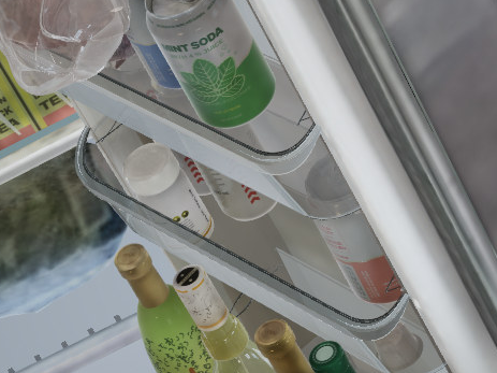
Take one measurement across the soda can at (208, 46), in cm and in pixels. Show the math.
Actual span ≈ 6.5 cm
Edge pixels: (171, 68), (246, 25)
Apparent span = √((246 − 171)² + (68 − 25)²) = 86 px
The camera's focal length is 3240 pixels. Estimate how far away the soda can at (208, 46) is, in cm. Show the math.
Distance = focal length × actual span / apparent span = 3240 × 6.5 / 86 = 244.9 cm
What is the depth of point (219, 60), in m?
2.409
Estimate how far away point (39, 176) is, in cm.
315.4
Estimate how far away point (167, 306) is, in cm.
269.9
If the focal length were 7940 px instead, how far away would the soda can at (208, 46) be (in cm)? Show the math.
Distance = focal length × actual span / apparent span = 7940 × 6.5 / 86 = 600.1 cm
